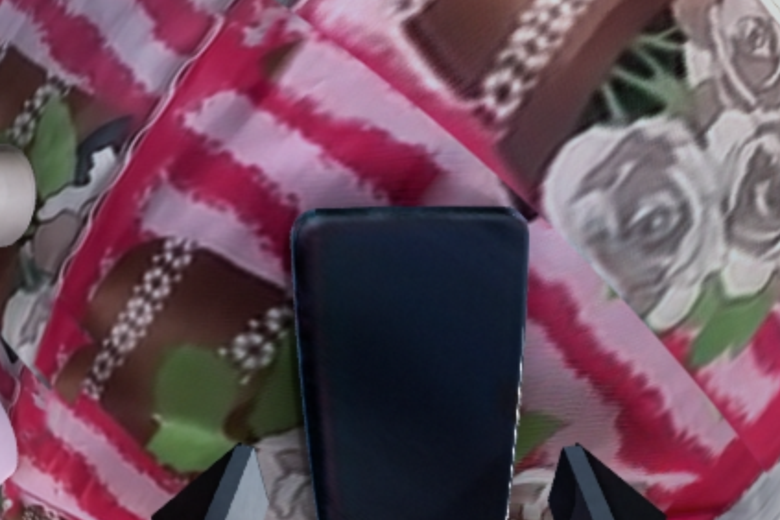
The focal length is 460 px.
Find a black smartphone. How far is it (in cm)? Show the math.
Location: (437, 356)
Opposite edges: (302, 394), (521, 394)
Size in pixels = 521 - 302 = 219 px
Physical size ≈ 7.7 cm
Depth = focal length * physical size / size in pixels = 460 * 7.7 / 219 = 16.2 cm
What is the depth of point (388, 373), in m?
0.153
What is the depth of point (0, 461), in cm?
15.9
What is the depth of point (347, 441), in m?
0.159
